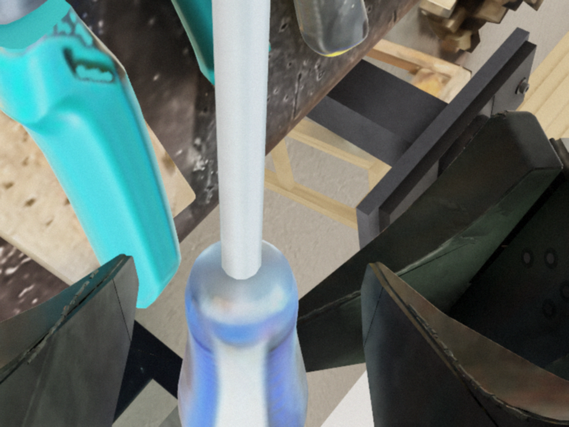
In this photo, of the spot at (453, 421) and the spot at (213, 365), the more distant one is the spot at (213, 365).
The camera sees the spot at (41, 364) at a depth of 9.3 centimetres.
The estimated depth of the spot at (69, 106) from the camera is 16.7 centimetres.
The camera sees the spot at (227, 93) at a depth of 9.3 centimetres.
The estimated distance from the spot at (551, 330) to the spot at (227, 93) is 11.5 centimetres.
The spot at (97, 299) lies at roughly 11.8 centimetres from the camera.
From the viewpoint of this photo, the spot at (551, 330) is 16.8 centimetres away.
